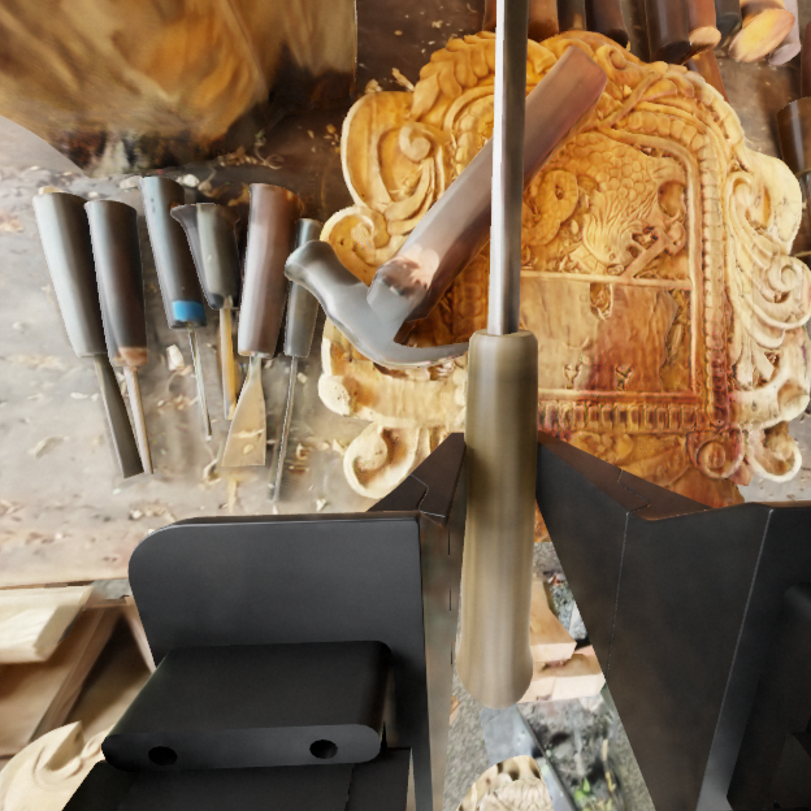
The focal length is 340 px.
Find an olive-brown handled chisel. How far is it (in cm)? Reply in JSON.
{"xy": [499, 503], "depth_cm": 9.0}
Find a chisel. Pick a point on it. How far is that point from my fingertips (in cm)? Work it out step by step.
Where the fingertips would meet: pixel (490, 450), depth ~ 10.8 cm
Chisel: pixel (83, 315), depth ~ 24.5 cm
Forward = object depth - fingertip depth = 24.5 - 10.8 = 13.7 cm
Right of the fingertips ~ -27.7 cm
Down from the fingertips ~ -6.0 cm
Distance = sqrt(forward**2 + right**2 + down**2) = sqrt(13.7**2 + (-27.7)**2 + (-6.0)**2) = 31.5 cm
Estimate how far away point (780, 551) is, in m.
0.035
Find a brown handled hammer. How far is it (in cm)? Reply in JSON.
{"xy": [424, 256], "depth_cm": 20.8}
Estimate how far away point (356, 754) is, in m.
0.031
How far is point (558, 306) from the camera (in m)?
0.245
